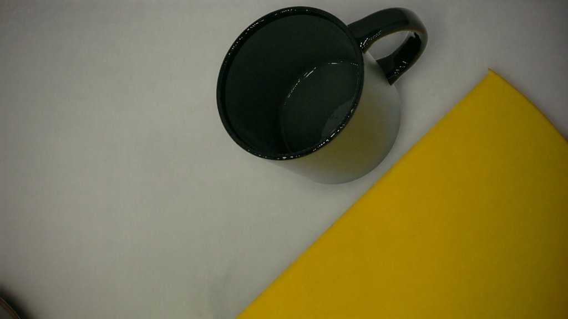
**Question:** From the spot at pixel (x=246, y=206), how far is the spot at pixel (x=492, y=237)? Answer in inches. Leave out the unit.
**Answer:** 6.5

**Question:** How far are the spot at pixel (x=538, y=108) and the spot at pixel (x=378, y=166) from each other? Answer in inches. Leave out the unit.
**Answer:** 4.1

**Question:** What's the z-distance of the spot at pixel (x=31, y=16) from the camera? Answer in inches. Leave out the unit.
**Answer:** 26.0

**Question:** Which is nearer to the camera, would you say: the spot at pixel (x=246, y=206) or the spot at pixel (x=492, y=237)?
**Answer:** spot at pixel (x=492, y=237)

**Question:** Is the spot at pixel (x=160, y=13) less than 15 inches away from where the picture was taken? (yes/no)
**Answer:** No

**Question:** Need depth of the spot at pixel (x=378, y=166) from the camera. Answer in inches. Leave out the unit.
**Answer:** 19.9

